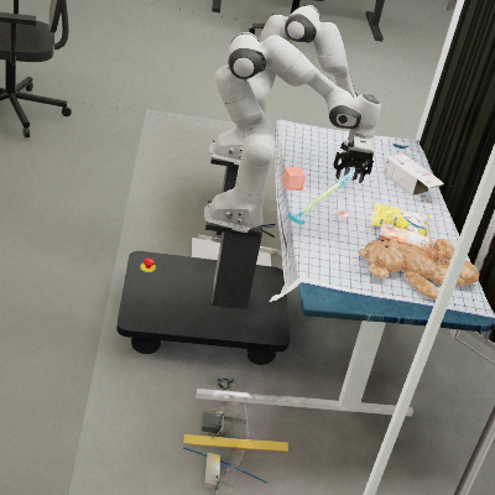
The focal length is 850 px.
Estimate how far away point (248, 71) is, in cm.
276.9
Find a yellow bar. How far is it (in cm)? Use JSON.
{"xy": [217, 443], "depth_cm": 320.9}
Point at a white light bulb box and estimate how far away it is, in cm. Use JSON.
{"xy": [400, 171], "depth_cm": 371.1}
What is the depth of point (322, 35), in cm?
323.5
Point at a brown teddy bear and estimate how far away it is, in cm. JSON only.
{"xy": [426, 260], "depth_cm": 313.9}
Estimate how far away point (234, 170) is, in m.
3.583
